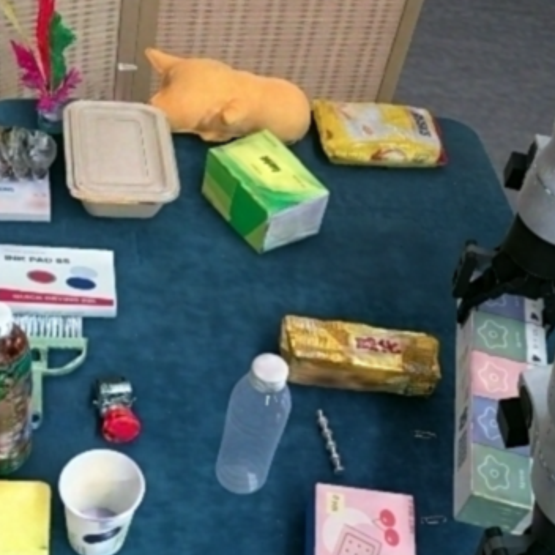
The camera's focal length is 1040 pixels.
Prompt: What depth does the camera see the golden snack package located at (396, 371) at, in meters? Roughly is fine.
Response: Approximately 1.1 meters

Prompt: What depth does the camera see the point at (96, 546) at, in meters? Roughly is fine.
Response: Approximately 0.9 meters

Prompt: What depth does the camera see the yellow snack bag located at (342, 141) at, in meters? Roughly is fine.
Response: Approximately 1.4 meters

